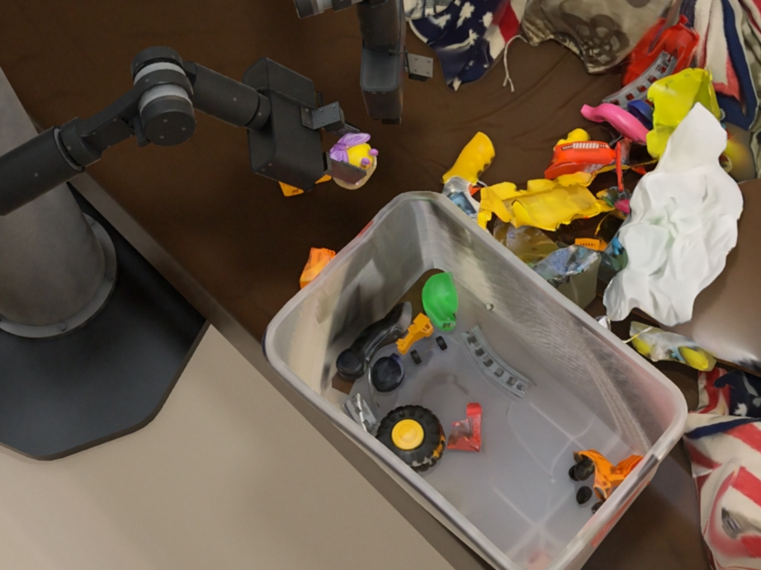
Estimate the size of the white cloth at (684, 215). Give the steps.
Physical size ≈ 26.1 cm
Edge pixels: (649, 314), (718, 121)
Size in the image = √((718 - 649)² + (314 - 121)²) = 205 px
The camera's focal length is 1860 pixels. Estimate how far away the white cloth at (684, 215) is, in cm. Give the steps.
Depth = focal length · physical size / size in the image = 1860 · 26.1 / 205 = 236.8 cm
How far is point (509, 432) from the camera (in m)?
2.302
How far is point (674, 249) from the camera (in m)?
2.265
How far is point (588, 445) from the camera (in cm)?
229.0
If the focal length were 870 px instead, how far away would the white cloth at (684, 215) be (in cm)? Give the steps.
Depth = focal length · physical size / size in the image = 870 · 26.1 / 205 = 110.8 cm
